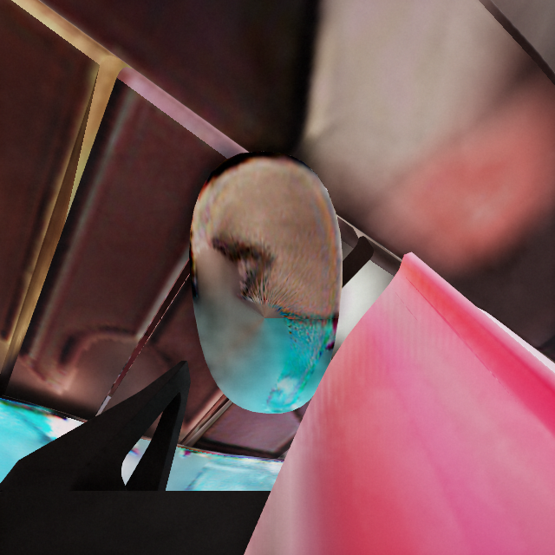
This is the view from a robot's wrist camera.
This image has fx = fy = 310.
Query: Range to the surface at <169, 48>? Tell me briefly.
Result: Its depth is about 9.6 cm.
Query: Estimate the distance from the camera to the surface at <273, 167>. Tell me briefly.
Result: Close to 10.4 cm.
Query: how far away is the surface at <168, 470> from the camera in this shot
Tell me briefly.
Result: Roughly 12.6 cm from the viewpoint.
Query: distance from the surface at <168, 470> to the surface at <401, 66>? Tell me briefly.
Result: Best guess: 16.8 cm.
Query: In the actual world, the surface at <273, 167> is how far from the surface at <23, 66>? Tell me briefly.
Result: Straight line: 9.1 cm.
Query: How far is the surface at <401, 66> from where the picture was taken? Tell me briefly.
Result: The depth is 9.4 cm.
